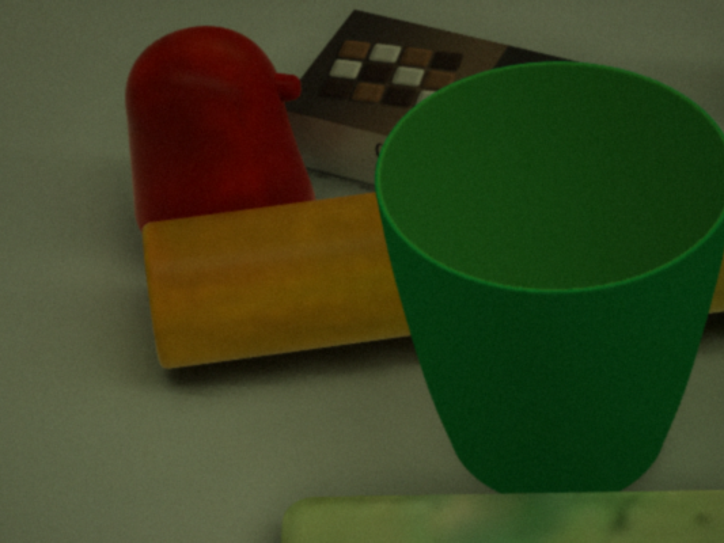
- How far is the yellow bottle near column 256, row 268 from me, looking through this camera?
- approx. 55.7 centimeters
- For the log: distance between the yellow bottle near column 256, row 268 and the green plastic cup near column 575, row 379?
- approx. 9.7 centimeters
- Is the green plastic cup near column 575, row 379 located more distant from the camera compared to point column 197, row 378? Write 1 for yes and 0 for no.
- 0
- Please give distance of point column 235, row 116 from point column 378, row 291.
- approx. 5.5 centimeters
